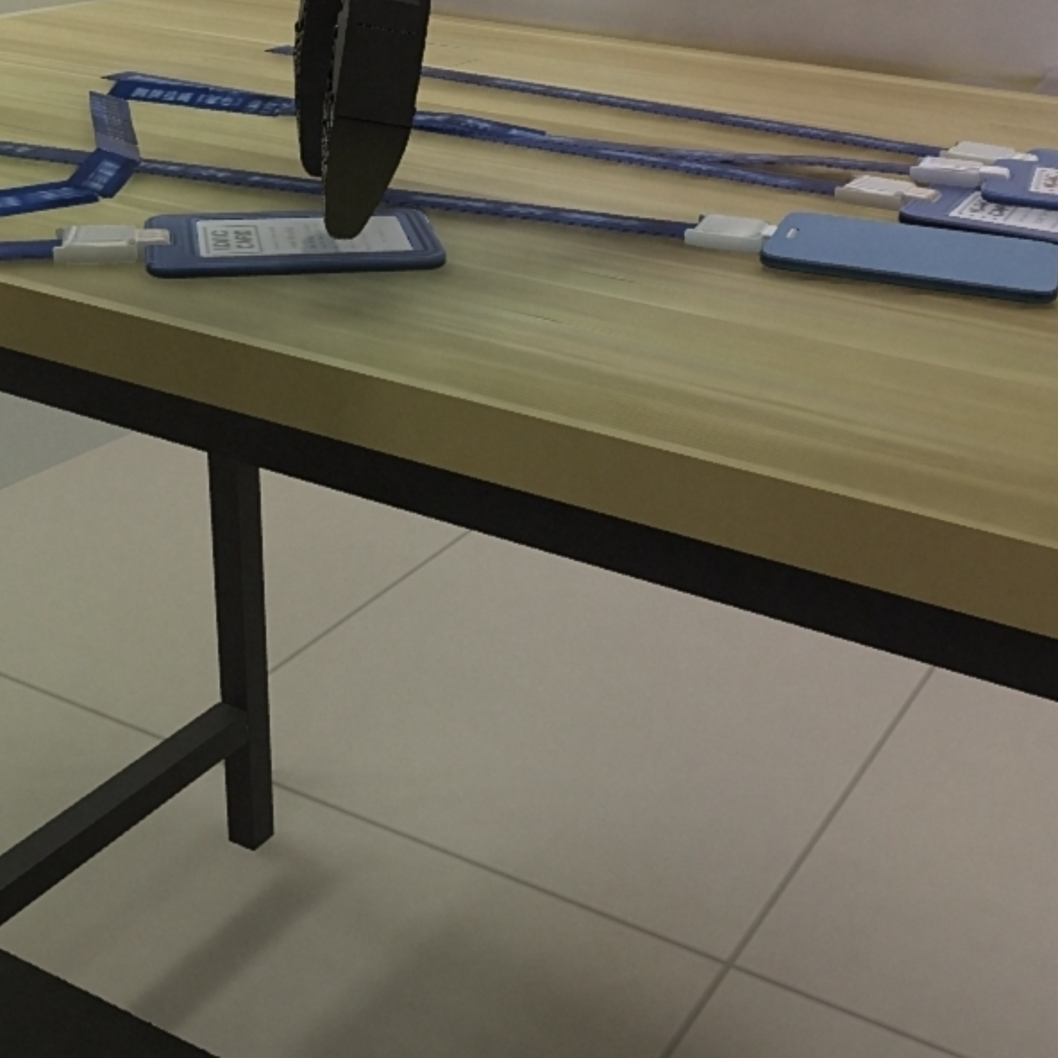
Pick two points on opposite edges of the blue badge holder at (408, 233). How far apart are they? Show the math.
True size ~ 10.9 cm
Edges: (145, 247), (437, 239)
Size in the image = sqrt((437 - 145)**2 + (247 - 239)**2) = 292 px
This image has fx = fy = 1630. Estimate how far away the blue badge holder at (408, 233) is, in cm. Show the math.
Depth = focal length * true size / size in the image = 1630 * 10.9 / 292 = 60.8 cm
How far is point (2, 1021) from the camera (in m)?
0.865
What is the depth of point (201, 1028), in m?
1.265
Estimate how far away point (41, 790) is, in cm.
153.5
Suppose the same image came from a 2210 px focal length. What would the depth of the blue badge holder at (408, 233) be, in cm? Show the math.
Depth = focal length * true size / size in the image = 2210 * 10.9 / 292 = 82.5 cm
